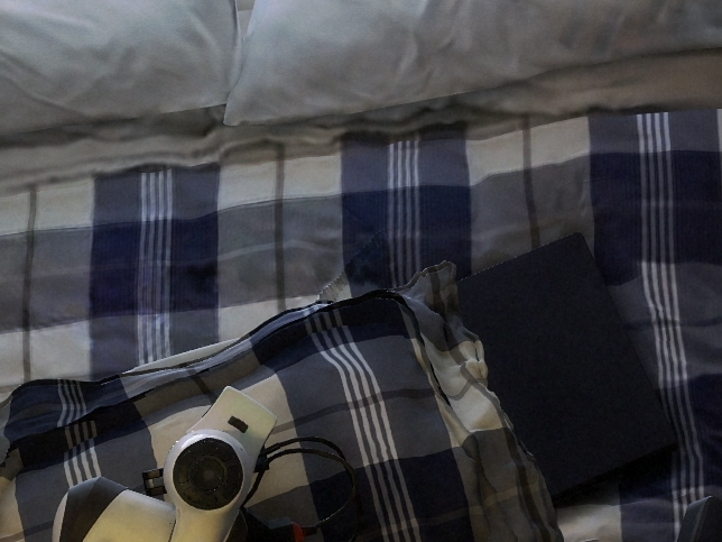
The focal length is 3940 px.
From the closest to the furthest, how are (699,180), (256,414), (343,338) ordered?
(256,414), (343,338), (699,180)

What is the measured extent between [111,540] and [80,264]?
41.30 inches

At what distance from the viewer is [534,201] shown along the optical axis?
4807mm

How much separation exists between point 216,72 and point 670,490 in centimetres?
83.6

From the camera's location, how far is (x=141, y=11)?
497.0 cm

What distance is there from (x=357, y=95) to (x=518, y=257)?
1.028ft

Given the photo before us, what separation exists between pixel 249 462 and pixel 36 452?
0.466 meters

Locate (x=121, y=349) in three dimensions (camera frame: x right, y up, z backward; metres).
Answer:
(-0.289, -0.095, -4.771)

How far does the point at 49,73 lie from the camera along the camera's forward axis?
4969 mm

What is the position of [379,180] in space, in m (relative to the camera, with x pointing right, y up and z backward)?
(0.023, 0.112, -4.860)

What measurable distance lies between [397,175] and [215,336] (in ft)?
1.024

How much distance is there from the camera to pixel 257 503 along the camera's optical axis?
414.7 centimetres

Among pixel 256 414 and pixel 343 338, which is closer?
pixel 256 414

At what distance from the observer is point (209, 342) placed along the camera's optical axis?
4753 mm

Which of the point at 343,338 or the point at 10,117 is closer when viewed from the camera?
the point at 343,338

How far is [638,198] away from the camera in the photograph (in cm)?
475.2

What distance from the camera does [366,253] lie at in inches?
189.39

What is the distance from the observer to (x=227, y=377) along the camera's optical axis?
4265 millimetres

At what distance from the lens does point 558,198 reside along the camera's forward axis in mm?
4795

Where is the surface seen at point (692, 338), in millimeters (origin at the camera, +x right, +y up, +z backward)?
(389, -79, -4629)

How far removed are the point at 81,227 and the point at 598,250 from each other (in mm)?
651

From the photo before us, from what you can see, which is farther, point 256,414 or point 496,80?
point 496,80

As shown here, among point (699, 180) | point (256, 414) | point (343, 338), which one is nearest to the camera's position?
point (256, 414)
